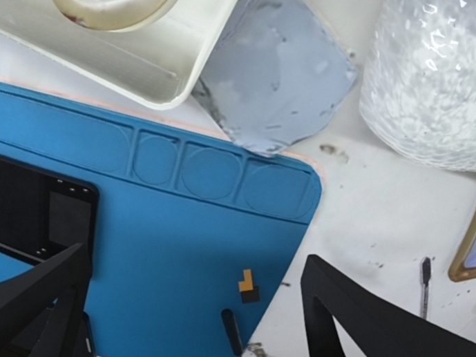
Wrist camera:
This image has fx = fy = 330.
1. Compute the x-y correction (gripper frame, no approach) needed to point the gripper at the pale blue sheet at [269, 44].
Right 3.1 cm; up 6.6 cm.
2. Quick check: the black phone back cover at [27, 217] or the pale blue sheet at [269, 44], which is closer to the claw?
The pale blue sheet.
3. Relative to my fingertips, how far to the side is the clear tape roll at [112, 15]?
Left 3.6 cm.
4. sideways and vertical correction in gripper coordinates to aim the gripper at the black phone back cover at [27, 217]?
Left 10.7 cm; down 3.3 cm.
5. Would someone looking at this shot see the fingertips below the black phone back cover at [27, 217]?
Yes.
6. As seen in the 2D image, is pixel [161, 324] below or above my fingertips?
Below.
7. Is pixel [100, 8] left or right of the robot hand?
Left.
